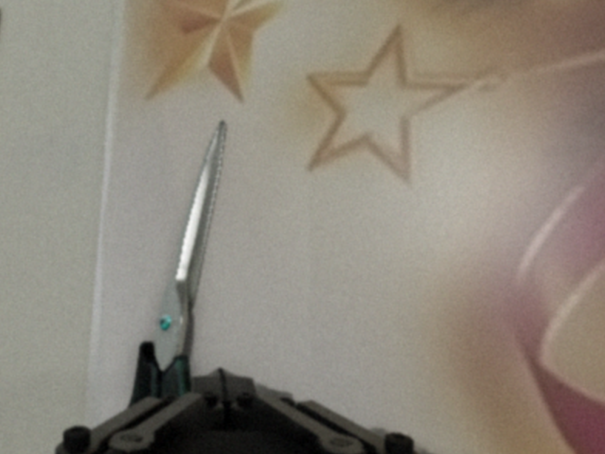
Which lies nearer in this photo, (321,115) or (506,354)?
(506,354)

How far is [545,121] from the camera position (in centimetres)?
20.2

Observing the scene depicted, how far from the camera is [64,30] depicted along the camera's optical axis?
33.4 cm

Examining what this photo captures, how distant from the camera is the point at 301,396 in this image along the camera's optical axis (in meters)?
0.22

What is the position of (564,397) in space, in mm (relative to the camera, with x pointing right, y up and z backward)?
(85, -58, -184)

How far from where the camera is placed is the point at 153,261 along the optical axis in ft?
0.85

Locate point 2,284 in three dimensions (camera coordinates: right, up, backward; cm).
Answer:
(-22.4, -4.3, -30.6)

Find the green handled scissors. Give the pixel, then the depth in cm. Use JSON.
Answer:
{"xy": [165, 352], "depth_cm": 23.2}

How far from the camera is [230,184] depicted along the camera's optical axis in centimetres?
25.1

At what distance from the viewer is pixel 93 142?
299 millimetres

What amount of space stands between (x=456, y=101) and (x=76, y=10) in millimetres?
292

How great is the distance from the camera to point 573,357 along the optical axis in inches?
7.30

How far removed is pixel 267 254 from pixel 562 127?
0.13m

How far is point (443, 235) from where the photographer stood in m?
0.21

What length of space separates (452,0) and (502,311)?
13.5 centimetres

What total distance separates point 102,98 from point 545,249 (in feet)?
0.89

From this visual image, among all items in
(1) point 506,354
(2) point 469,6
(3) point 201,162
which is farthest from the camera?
(3) point 201,162
